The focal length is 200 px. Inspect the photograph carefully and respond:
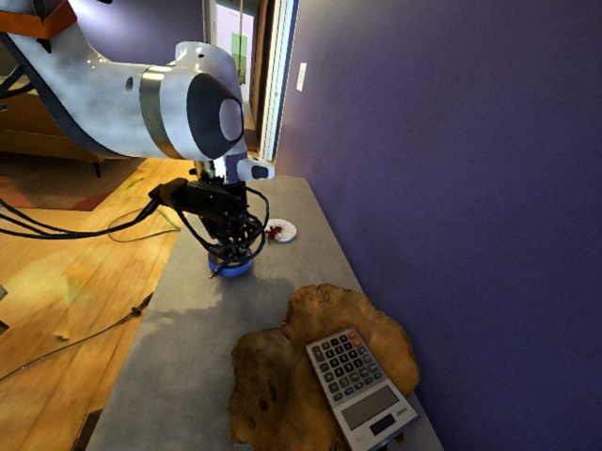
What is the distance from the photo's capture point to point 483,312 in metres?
0.275

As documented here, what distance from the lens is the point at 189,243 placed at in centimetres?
49.9

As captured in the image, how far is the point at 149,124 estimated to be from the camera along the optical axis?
0.660 ft

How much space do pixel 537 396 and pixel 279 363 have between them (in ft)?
1.007

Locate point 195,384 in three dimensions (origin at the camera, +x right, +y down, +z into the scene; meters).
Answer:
(-0.149, 0.225, 0.288)

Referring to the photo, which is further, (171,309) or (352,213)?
(352,213)

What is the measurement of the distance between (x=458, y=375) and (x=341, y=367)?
17.0 cm

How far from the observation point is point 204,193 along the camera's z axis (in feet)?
0.960

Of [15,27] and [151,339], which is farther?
[151,339]

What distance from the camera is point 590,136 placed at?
19.7 centimetres

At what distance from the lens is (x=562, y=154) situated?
213 mm

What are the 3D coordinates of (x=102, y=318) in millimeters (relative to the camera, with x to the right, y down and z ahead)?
(-972, 453, 995)

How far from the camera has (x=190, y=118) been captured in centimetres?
19.8

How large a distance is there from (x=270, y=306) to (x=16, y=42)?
1.412 feet

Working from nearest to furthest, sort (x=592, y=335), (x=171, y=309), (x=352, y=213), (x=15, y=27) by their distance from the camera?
1. (x=15, y=27)
2. (x=592, y=335)
3. (x=171, y=309)
4. (x=352, y=213)

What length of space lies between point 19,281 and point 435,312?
182.0 centimetres

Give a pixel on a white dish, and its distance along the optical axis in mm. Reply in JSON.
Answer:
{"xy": [285, 226], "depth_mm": 631}

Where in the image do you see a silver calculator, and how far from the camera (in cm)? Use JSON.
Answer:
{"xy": [363, 427], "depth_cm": 25.3}

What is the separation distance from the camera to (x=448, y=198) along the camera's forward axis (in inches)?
12.86
